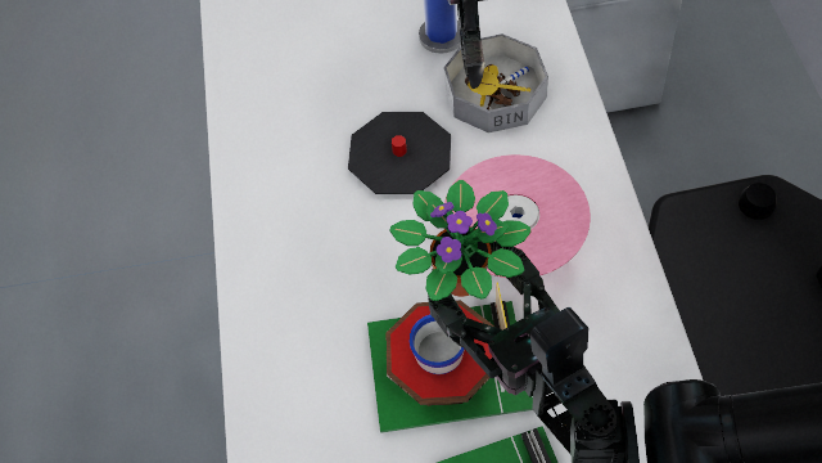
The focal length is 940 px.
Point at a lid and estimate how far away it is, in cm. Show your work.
Location: (410, 161)
Endpoints: (349, 153), (450, 153)
Size in pixels = 450 − 349 = 101 px
Physical size ≈ 15.1 cm
Depth = focal length × physical size / size in pixels = 940 × 15.1 / 101 = 140.5 cm
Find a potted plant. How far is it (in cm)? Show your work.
Location: (461, 272)
Endpoints: (399, 241), (526, 238)
Size in pixels = √((526 − 399)² + (241 − 238)²) = 127 px
Physical size ≈ 13.7 cm
Depth = focal length × physical size / size in pixels = 940 × 13.7 / 127 = 101.4 cm
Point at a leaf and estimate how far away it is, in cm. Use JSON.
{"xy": [488, 79], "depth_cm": 138.8}
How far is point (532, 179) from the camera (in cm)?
127.5
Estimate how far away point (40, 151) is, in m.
2.48
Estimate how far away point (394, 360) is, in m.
1.15
